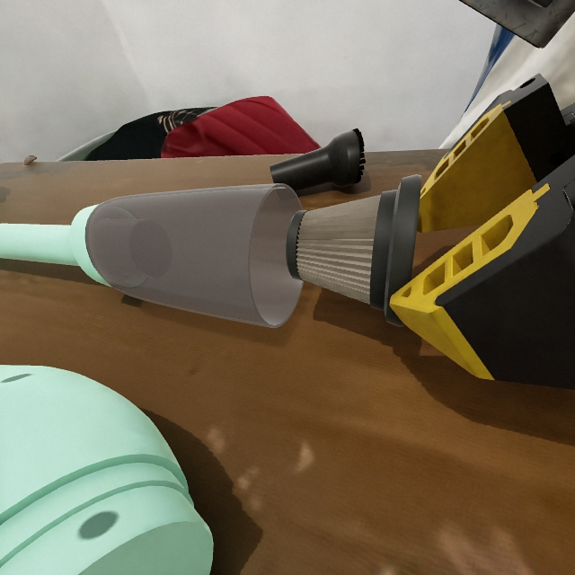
Q1. Which is nearer to us in this shot, the spot at pixel (x=452, y=358) or the beige pleated filter at pixel (x=357, y=238)?
A1. The spot at pixel (x=452, y=358) is nearer the lens.

Q2. Depth reading at the smoky clear dust cup at pixel (x=124, y=239), in inches?
A2. Depth: 7 inches.

Q3. From where the camera is, is the black brush nozzle at pixel (x=296, y=174) the more distant one compared to the spot at pixel (x=420, y=387)?
A3. yes

Q4. How far away from the viewer does the spot at pixel (x=521, y=94) sit, in inches?
A4. Roughly 5 inches.

Q5. Estimate the distance that separates the black brush nozzle at pixel (x=296, y=174) and the smoky clear dust cup at pixel (x=124, y=239). In inches, please.
A5. My estimate is 7 inches.

Q6. Let me check the distance from the spot at pixel (x=420, y=387) to the spot at pixel (x=445, y=173). In inches, please.
A6. Around 4 inches, point to point.

